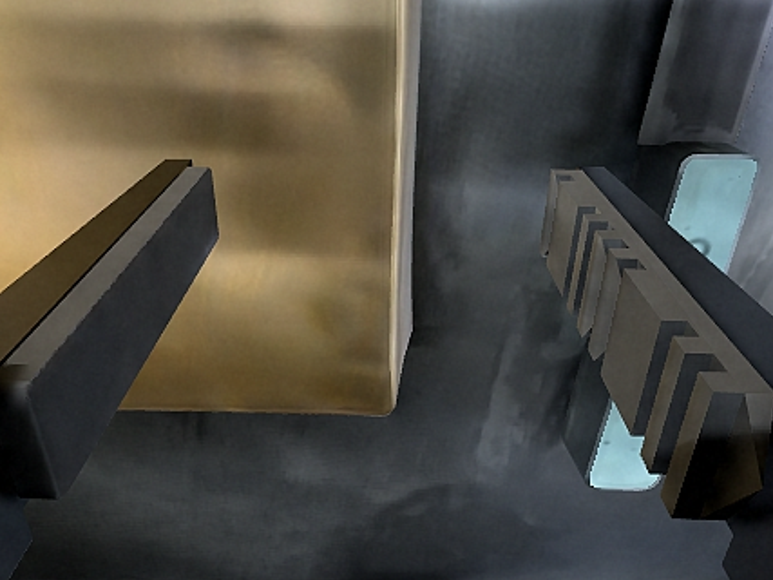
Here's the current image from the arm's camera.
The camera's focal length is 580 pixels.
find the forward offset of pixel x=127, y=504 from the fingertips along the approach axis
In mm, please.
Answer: About 85 mm
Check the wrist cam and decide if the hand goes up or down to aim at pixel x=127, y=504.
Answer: Down
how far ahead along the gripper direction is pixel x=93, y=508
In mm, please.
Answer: About 85 mm
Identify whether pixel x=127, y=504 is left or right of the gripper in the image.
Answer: Left
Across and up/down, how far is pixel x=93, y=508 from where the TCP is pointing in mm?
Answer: 116 mm left and 171 mm down
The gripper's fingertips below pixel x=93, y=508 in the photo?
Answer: No
